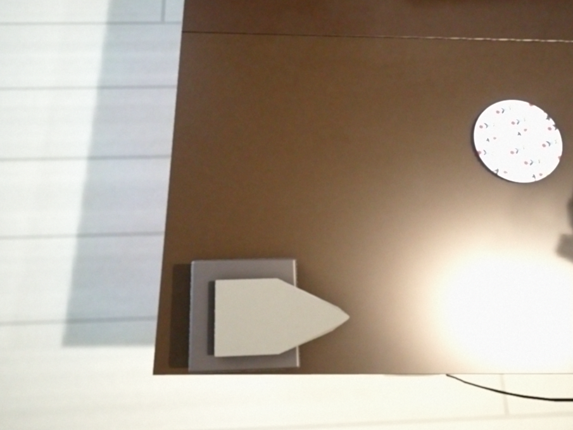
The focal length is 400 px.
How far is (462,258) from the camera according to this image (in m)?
0.421

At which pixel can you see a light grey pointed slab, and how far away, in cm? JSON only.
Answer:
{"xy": [276, 318], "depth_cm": 35.4}

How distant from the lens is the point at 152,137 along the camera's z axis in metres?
0.878

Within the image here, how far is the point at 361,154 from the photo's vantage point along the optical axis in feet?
1.467

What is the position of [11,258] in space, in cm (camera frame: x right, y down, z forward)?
(-55.0, 8.7, 81.4)

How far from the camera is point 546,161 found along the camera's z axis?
44.2cm

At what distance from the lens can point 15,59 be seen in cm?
91.8

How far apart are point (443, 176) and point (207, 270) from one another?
27.6cm

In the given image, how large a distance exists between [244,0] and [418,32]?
0.220 m

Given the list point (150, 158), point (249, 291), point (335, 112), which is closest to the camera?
point (249, 291)

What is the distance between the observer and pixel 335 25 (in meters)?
0.486

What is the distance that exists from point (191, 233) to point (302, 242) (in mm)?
118

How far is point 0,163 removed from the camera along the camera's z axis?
860mm

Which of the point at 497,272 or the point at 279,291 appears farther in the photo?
the point at 497,272

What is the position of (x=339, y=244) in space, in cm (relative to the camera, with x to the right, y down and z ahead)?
(5.7, 3.1, 42.3)

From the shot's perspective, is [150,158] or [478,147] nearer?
[478,147]

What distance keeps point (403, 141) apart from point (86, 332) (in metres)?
0.691

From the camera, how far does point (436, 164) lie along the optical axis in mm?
446
